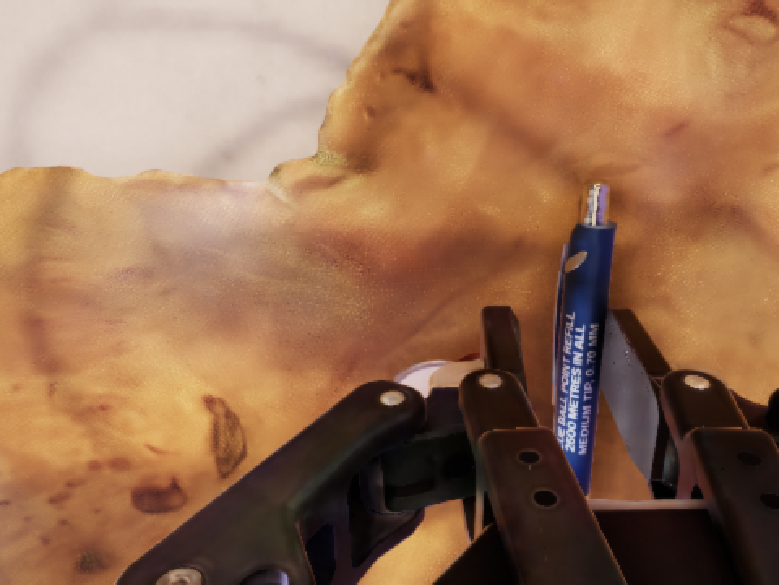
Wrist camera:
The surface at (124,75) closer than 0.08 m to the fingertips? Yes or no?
No
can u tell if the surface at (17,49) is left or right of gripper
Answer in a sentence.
I'm going with left.
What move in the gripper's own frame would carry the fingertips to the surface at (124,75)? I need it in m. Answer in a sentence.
You'd move 0.108 m to the left, 0.063 m up and 0.026 m forward.
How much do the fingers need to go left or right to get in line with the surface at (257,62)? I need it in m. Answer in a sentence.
My estimate is 0.074 m to the left.
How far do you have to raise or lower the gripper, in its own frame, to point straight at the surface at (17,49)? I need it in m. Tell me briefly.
0.069 m up in the tool frame.
